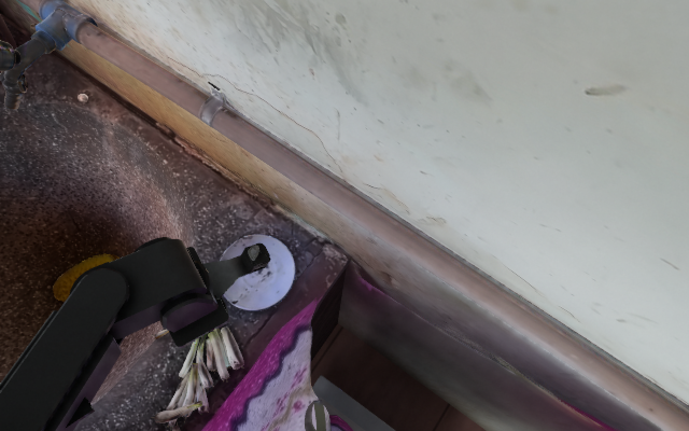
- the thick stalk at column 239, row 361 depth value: 624 mm
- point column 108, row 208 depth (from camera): 888 mm
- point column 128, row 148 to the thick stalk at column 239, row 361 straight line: 394 mm
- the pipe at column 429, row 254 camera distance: 437 mm
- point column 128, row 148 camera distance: 773 mm
